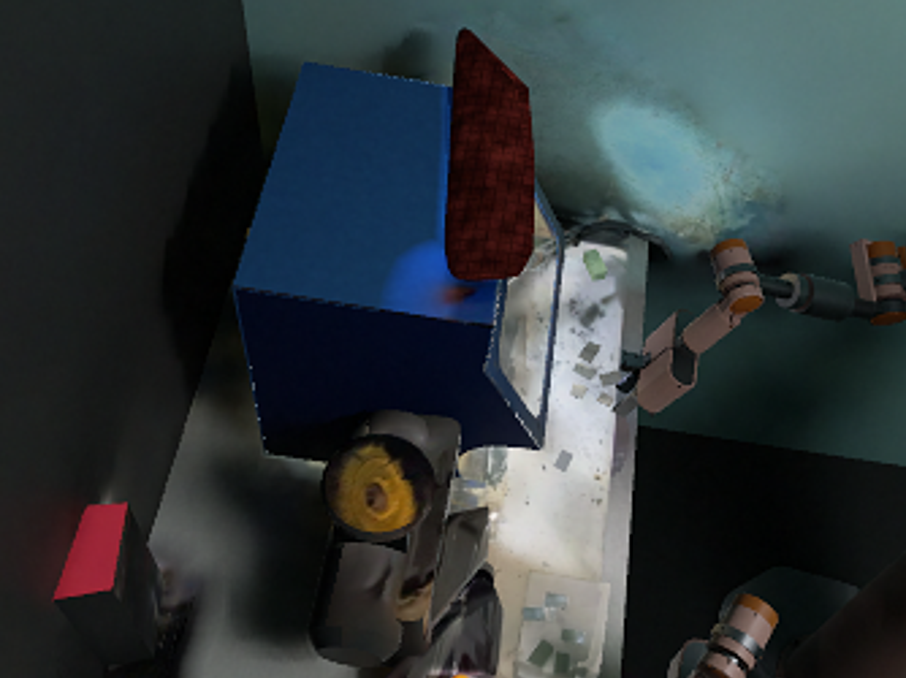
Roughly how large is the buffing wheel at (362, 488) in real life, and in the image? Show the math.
True size ≈ 13.9 cm
Endpoints: (320, 488), (436, 488)
Size in the image = 436 − 320 = 116 px
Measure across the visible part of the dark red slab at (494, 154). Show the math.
True size ≈ 11.2 cm
Endpoints: (448, 154), (534, 154)
Size in the image = 534 − 448 = 86 px
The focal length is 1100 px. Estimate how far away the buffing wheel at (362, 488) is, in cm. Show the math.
Depth = focal length × true size / size in the image = 1100 × 13.9 / 116 = 131.8 cm
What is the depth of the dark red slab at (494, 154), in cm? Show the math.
Depth = focal length × true size / size in the image = 1100 × 11.2 / 86 = 143.3 cm
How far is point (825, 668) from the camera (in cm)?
211.0
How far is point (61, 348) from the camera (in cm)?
114.5
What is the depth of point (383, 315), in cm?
130.9
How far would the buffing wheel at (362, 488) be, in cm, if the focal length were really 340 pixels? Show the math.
Depth = focal length × true size / size in the image = 340 × 13.9 / 116 = 40.7 cm
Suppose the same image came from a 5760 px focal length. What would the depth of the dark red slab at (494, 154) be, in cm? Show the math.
Depth = focal length × true size / size in the image = 5760 × 11.2 / 86 = 750.1 cm
